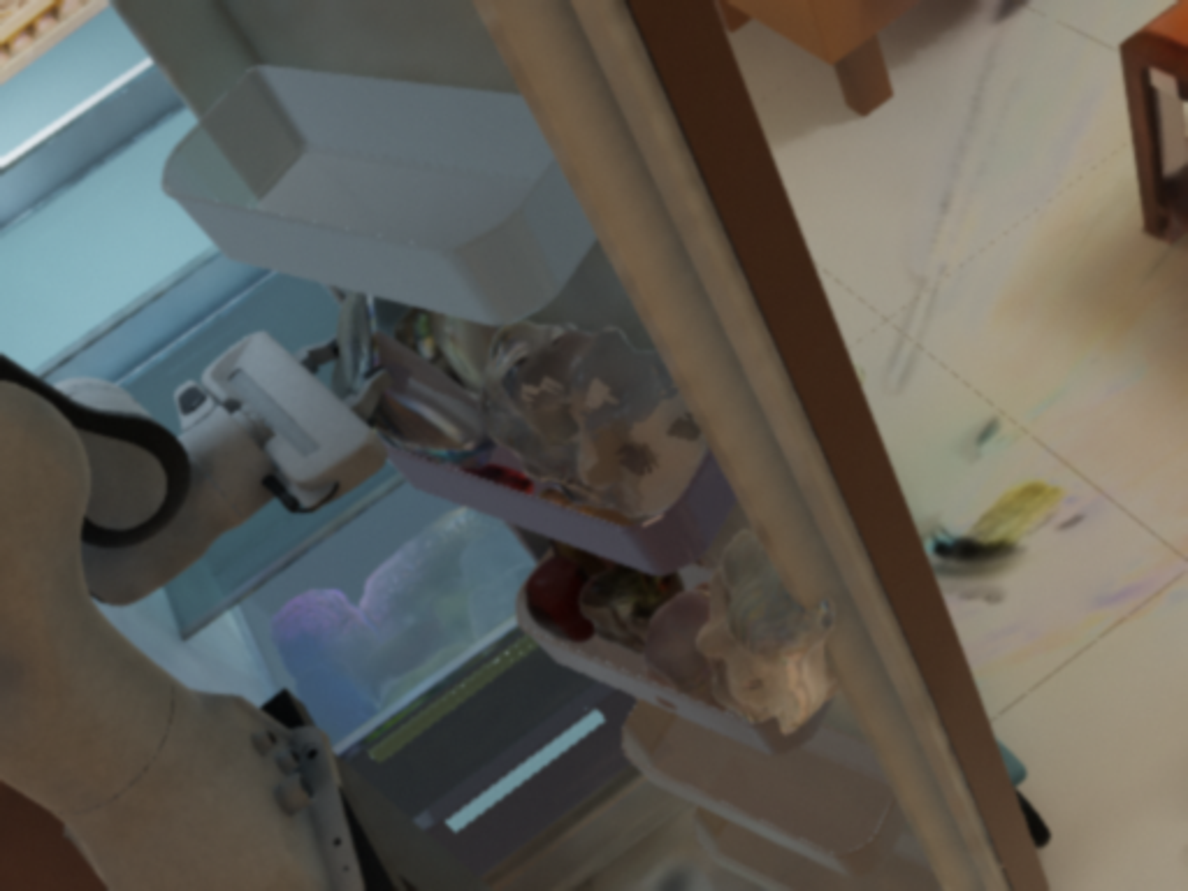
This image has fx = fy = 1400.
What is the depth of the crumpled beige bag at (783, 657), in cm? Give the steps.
True span ≈ 15.7 cm
Endpoints: (710, 592), (828, 698)
Span in the image = √((828 - 710)² + (698 - 592)²) = 159 px
Distance = focal length · true span / span in the image = 1400 · 15.7 / 159 = 138.2 cm
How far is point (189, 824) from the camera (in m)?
0.880
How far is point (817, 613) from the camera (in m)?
1.287
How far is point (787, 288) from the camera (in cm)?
102.3
